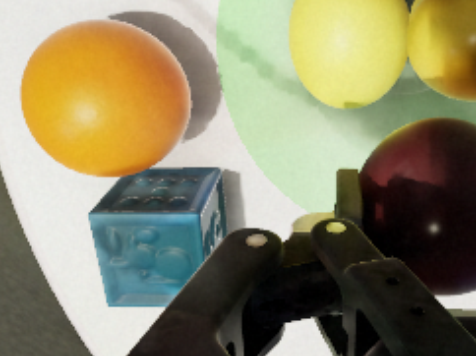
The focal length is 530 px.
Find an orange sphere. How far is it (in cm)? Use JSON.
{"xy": [111, 75], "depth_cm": 20.9}
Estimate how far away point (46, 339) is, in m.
1.732
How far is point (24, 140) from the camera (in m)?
0.292
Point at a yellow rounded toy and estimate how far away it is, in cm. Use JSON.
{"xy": [360, 58], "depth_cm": 21.0}
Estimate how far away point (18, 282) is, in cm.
164.0
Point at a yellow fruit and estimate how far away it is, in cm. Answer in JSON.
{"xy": [465, 14], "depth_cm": 19.6}
